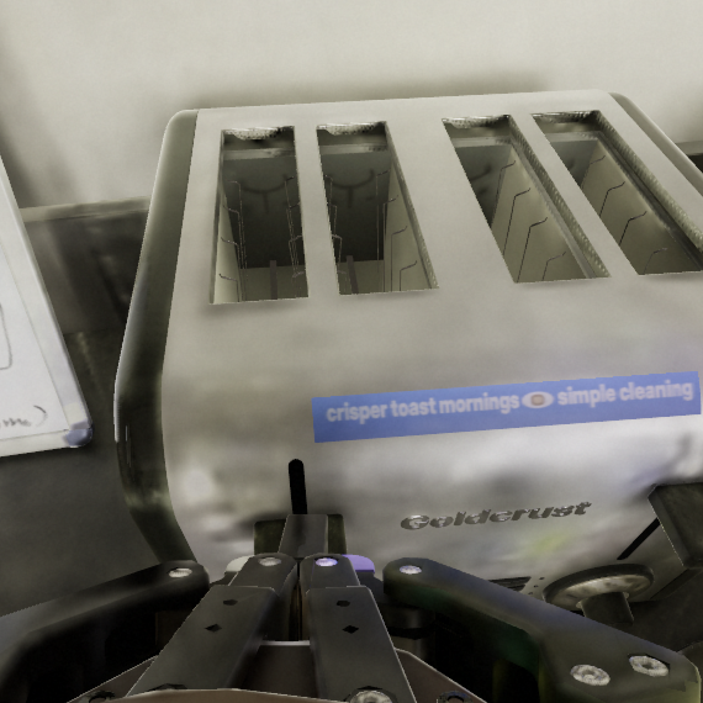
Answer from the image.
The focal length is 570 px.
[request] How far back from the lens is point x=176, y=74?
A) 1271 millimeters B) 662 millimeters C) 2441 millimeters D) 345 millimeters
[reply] D
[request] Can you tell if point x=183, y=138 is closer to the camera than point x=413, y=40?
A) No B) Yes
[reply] B
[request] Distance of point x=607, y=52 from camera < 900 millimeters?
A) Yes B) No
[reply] A
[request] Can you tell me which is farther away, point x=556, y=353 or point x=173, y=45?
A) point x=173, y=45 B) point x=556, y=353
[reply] A
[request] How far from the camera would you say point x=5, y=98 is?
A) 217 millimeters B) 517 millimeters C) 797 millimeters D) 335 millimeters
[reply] D
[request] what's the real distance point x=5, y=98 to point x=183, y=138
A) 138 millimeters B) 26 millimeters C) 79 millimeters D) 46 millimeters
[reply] A
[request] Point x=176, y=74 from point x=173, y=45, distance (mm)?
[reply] 16 millimeters
